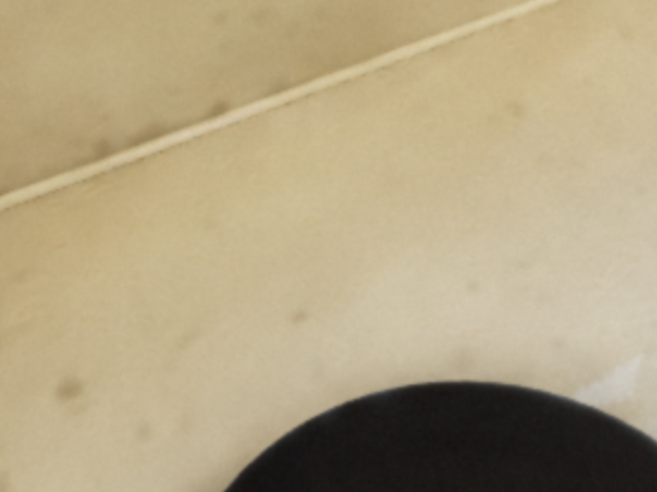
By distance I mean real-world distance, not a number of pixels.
The segment joining point 285,287 and point 125,290 has a length of 28 mm.
The segment joining point 378,423 and point 553,435 has a length of 22 mm.
The segment joining point 292,287 and point 46,70 has a length of 59 mm.
Measured from the camera, point 292,287 is 165 mm away.
Of point 553,435 and point 125,290, the one sitting further away is point 125,290.
